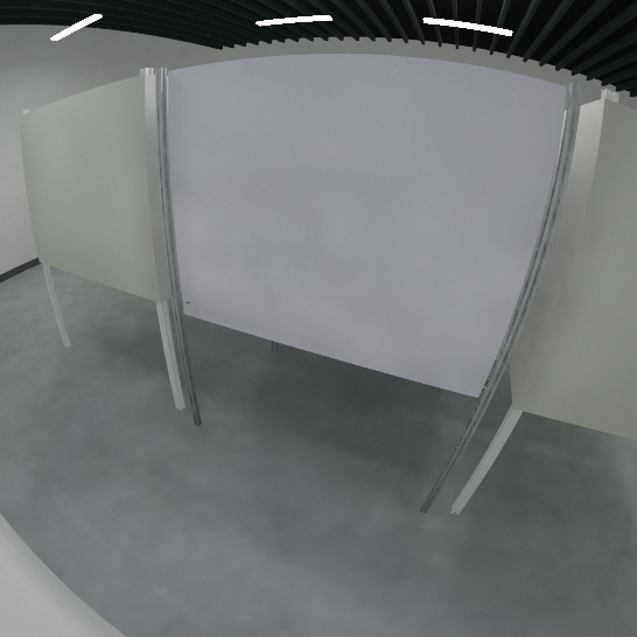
Say the depth of the spot at 536,284. In cm, please.
87.9
Need depth of the spot at 494,376 from the camera. In cm, please.
104.5
Estimate the distance from the camera to the spot at 568,131. In cm, please.
67.2
